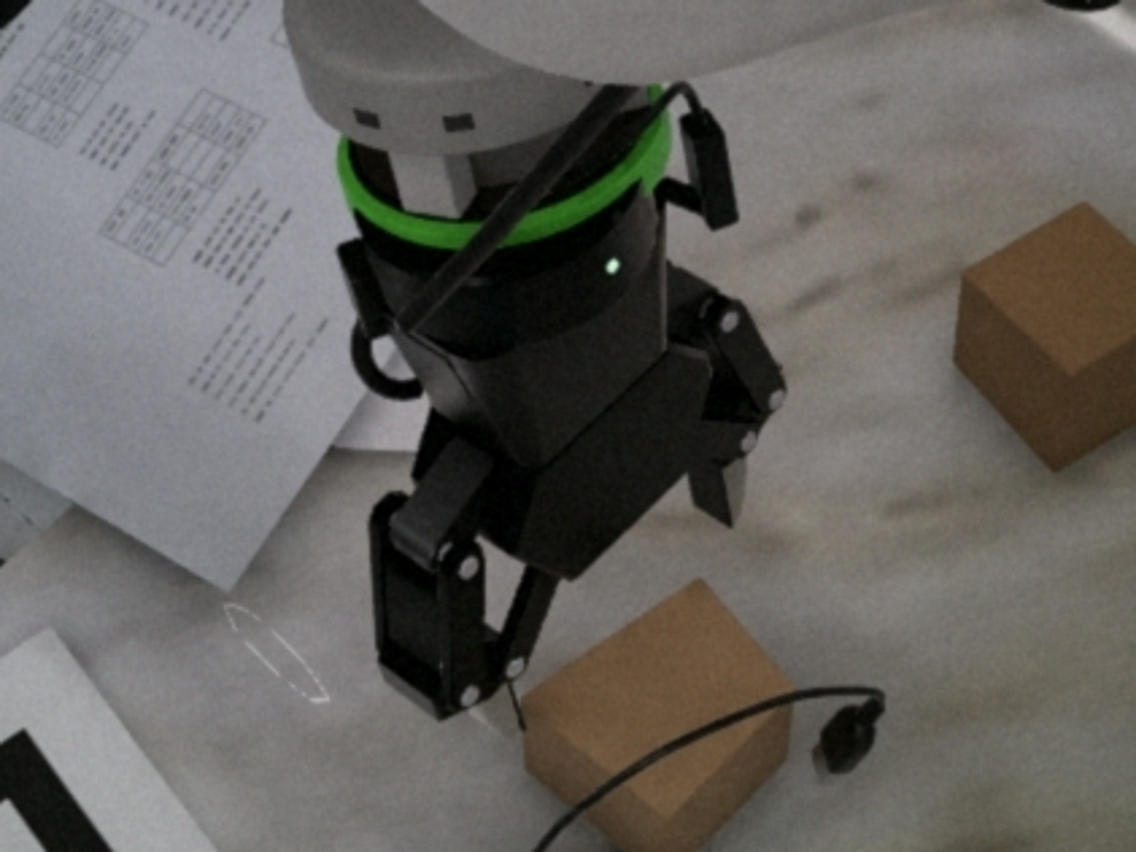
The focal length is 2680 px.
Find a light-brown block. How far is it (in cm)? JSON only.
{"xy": [1072, 306], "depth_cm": 88.0}
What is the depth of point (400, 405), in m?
0.935
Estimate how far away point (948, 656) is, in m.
0.878
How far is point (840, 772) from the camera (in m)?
0.830
